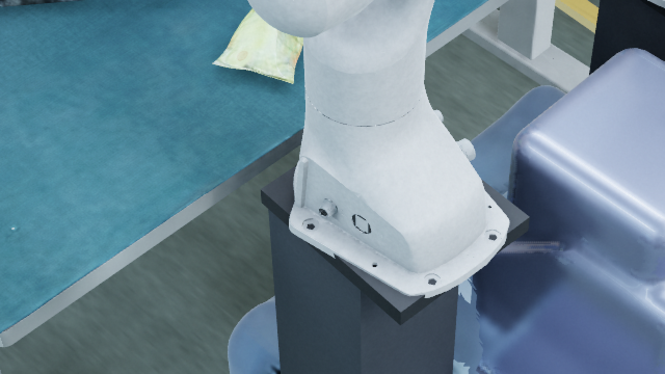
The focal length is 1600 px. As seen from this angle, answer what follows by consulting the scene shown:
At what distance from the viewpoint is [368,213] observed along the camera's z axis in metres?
1.479

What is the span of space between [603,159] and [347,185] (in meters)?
0.273

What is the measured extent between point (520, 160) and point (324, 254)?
229 millimetres

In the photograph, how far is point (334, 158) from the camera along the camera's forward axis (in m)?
1.475

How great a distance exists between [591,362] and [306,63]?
19.12 inches

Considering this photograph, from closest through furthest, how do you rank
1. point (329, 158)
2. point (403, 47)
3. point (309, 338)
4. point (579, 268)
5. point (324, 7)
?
point (324, 7)
point (403, 47)
point (329, 158)
point (579, 268)
point (309, 338)

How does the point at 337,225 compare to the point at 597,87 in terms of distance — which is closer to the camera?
the point at 337,225

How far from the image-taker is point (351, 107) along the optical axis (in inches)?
56.04

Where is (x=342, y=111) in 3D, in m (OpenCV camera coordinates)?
(0.009, -0.068, 1.431)

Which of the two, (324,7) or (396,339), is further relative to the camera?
(396,339)

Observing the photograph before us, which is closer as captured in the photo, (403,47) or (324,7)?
(324,7)

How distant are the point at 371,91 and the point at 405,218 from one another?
12.9 centimetres

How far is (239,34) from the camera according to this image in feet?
5.598

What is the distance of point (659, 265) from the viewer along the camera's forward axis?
1544 mm

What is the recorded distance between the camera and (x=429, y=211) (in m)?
1.465

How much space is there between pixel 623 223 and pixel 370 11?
1.142ft

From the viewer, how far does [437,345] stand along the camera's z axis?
1.750 metres

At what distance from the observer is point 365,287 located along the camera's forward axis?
4.927 feet

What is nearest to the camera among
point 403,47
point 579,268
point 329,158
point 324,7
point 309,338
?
point 324,7

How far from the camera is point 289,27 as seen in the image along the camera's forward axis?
4.185ft

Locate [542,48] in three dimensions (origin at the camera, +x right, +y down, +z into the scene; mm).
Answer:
(355, -234, 2694)

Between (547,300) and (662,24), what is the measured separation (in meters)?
0.352

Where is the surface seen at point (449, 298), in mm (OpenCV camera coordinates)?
(125, 119, 1700)
